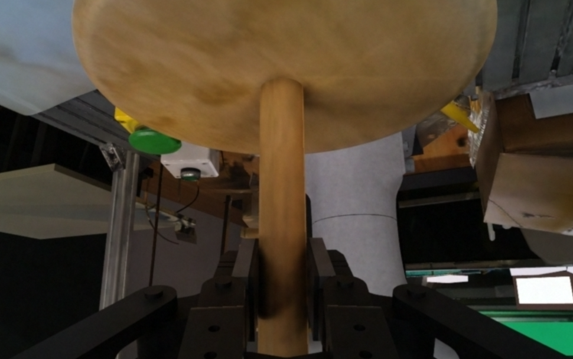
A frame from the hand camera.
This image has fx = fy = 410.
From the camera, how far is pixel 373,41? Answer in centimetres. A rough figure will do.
Pixel 373,41 lies at roughly 14 centimetres from the camera.
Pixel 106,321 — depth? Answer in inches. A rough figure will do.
Pixel 106,321 lies at roughly 4 inches from the camera.
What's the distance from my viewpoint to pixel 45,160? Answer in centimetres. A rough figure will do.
Seen from the camera, pixel 45,160 lies at a depth of 93 centimetres.
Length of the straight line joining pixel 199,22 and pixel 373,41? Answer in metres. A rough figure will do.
From pixel 199,22 to pixel 373,41 it is 0.06 metres.
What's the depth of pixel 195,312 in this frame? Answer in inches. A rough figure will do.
In camera coordinates, pixel 195,312 has a depth of 4 inches.
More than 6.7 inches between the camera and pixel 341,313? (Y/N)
N.
